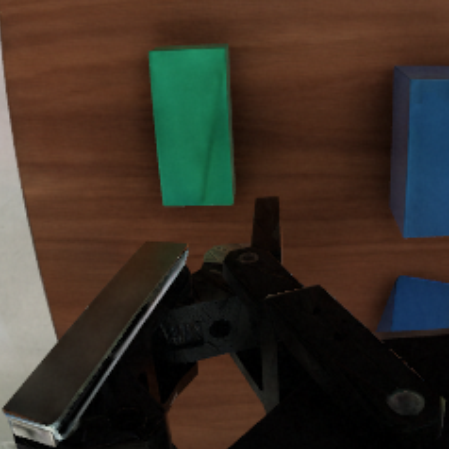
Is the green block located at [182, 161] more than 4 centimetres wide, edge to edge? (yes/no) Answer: no
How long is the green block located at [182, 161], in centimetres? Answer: 6.1 centimetres, roughly.
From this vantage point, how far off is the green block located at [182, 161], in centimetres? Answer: It's about 20.3 centimetres away.
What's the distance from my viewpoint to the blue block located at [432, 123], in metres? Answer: Its depth is about 0.187 metres.
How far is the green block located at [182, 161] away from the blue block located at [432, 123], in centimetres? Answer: Around 9.2 centimetres, point to point.
